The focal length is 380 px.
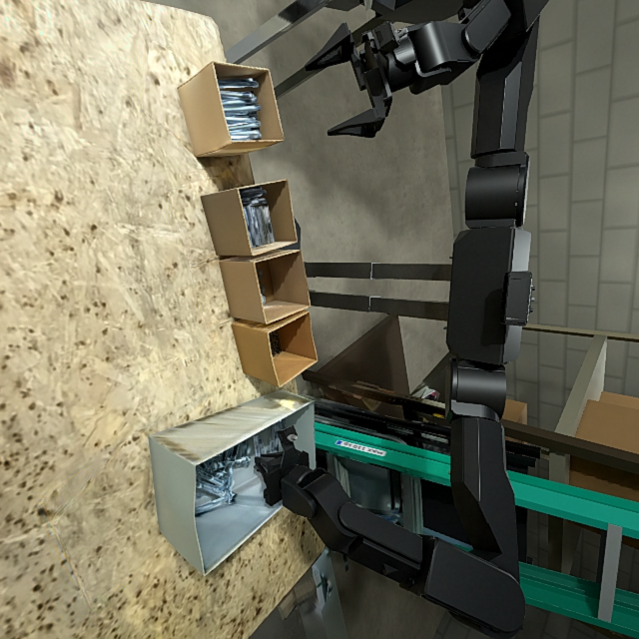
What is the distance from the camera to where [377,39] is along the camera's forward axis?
1.588ft

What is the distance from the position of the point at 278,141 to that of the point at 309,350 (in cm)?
38.4

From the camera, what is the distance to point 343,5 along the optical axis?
1035 millimetres

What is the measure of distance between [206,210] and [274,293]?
217 mm

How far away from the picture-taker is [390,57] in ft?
1.803

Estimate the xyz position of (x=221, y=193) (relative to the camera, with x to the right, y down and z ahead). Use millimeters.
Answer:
(-158, -203, 614)

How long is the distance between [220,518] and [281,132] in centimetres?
68.5

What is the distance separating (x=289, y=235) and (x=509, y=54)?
52.9 cm

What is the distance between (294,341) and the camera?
2.586ft

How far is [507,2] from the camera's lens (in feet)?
2.037

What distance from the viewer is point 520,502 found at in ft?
3.963

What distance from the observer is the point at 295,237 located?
68.8cm

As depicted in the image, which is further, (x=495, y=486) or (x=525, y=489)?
(x=525, y=489)

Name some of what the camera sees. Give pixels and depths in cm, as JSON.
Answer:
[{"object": "green ladder", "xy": [578, 606], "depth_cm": 126.5}, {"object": "brown cardboard bolt box", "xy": [206, 114], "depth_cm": 58.3}]

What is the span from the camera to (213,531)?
661mm

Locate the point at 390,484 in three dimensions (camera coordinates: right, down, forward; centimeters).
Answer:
(32.6, 75.5, 174.5)

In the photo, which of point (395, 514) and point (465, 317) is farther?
point (395, 514)

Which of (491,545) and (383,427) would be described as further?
(383,427)
